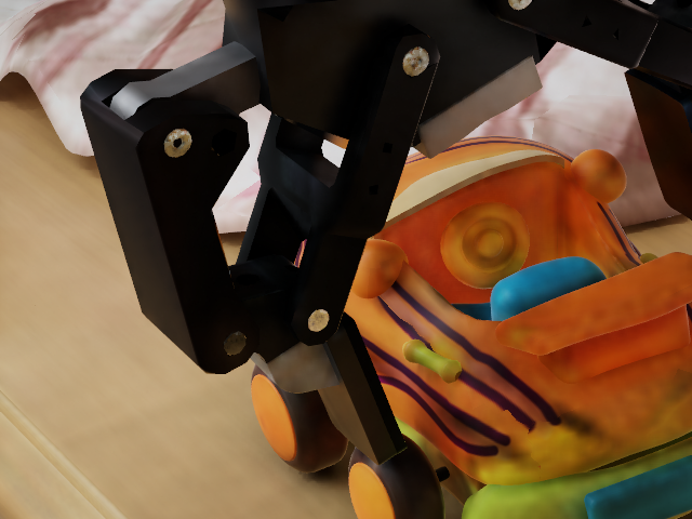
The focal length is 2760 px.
**Which is further off, point (306, 224) or point (597, 97)?**
point (597, 97)

**Which is further off, point (67, 53) or point (311, 452)?**
point (67, 53)

**Which is further off, point (197, 36) or point (491, 355)?**
point (197, 36)

**What depth would a depth sensor at the camera report for point (372, 396)? [millimetres]**
572

**Can you measure point (197, 36) to point (597, 97)? [millimetres]**
113

**Q: distance between point (306, 224) and point (491, 355)? [millimetres]**
51

**How far would I have to move to get from point (311, 452) to point (372, 396) in a straight line? [millimetres]**
52

